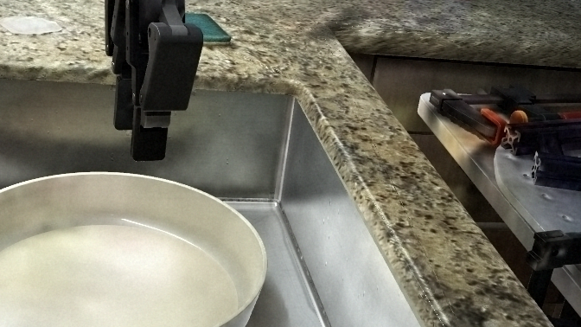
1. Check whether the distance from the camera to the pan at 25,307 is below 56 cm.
No
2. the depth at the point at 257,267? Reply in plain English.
From the viewpoint of this photo, the point at 257,267 is 87.4 cm away.
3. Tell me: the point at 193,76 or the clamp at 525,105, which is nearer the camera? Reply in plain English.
Out of the point at 193,76 and the clamp at 525,105, closest to the camera is the point at 193,76.
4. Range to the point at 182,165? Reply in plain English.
In camera coordinates, the point at 182,165 has a depth of 103.0 cm.
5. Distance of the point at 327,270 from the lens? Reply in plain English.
The camera is separated from the point at 327,270 by 88.0 cm.
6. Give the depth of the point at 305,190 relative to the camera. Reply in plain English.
The point at 305,190 is at a depth of 96.5 cm.
